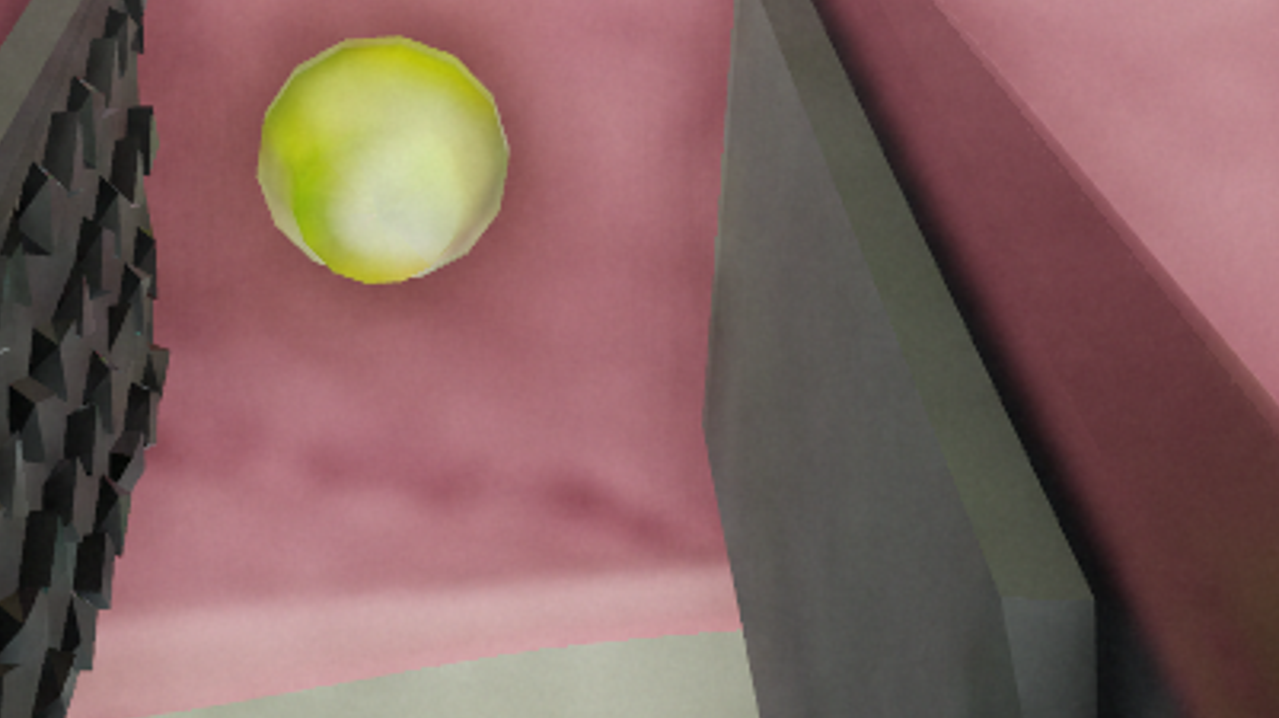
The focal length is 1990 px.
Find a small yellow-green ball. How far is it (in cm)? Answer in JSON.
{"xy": [374, 122], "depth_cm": 9.5}
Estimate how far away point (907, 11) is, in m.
0.074
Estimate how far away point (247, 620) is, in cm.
11.3
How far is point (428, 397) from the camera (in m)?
0.107
